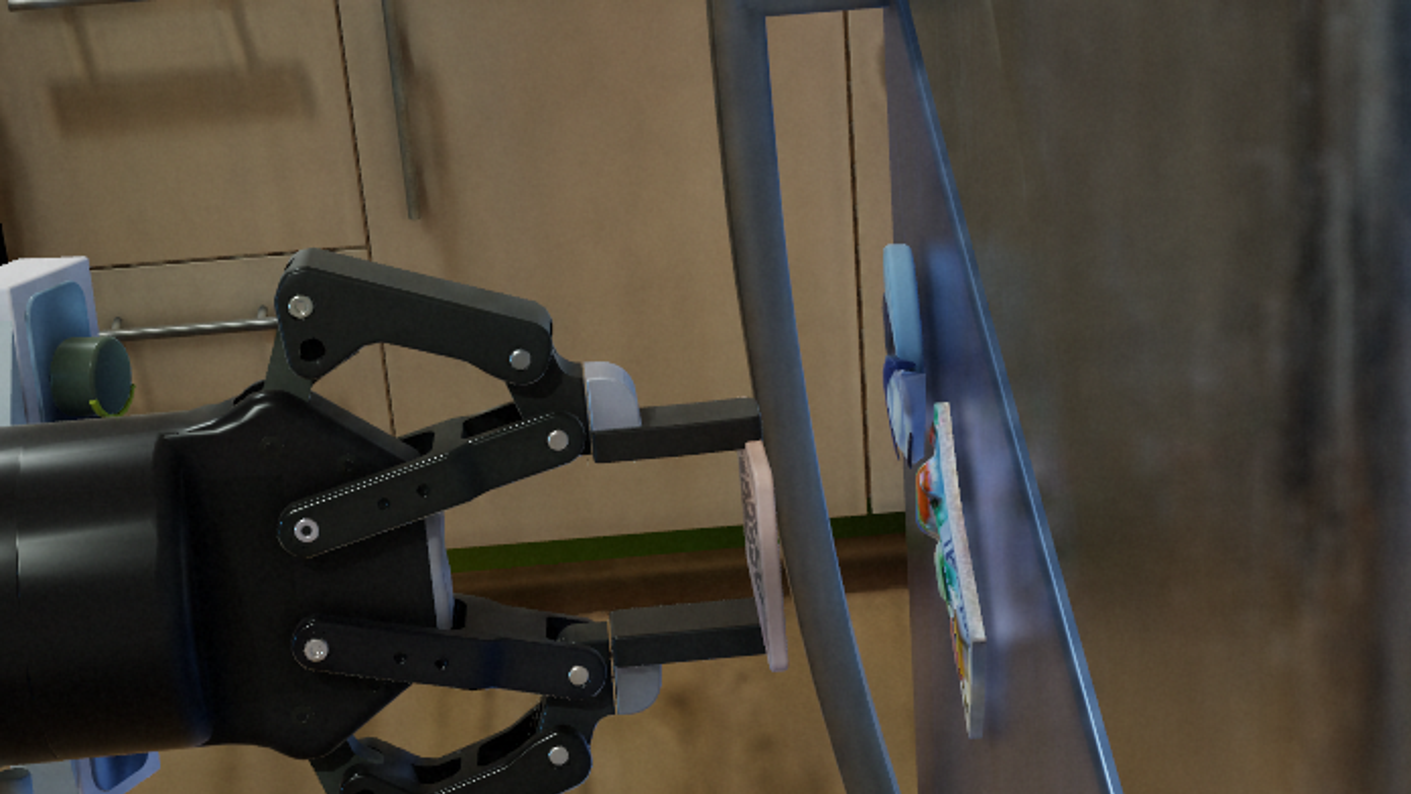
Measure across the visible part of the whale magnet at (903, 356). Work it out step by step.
Actual span: about 7.0 cm
Edges: (901, 243), (906, 458)
Span in the image = sqrt((906 - 901)^2 + (458 - 243)^2) = 215 px
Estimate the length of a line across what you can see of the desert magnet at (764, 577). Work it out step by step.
Actual span: about 5.1 cm
Edges: (753, 441), (773, 671)
Span in the image = sqrt((773 - 753)^2 + (671 - 441)^2) = 231 px
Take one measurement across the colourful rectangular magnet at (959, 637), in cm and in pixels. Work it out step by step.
Actual span: about 8.1 cm
Edges: (931, 457), (975, 738)
Span in the image = sqrt((975 - 931)^2 + (738 - 457)^2) = 284 px
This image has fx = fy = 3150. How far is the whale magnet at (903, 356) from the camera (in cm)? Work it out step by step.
Distance = focal length * actual span / span in the image = 3150 * 7.0 / 215 = 102.6 cm
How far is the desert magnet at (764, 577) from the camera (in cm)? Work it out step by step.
Distance = focal length * actual span / span in the image = 3150 * 5.1 / 231 = 69.5 cm
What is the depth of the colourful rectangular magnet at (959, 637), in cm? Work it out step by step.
Distance = focal length * actual span / span in the image = 3150 * 8.1 / 284 = 89.8 cm
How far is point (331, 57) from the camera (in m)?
2.62
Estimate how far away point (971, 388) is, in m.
0.86
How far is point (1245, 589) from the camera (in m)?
0.46
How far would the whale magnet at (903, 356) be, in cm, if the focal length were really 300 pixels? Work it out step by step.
Distance = focal length * actual span / span in the image = 300 * 7.0 / 215 = 9.8 cm
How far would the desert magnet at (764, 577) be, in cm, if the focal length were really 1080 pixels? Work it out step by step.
Distance = focal length * actual span / span in the image = 1080 * 5.1 / 231 = 23.8 cm
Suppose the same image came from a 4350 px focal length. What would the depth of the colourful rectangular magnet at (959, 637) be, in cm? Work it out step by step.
Distance = focal length * actual span / span in the image = 4350 * 8.1 / 284 = 124.1 cm
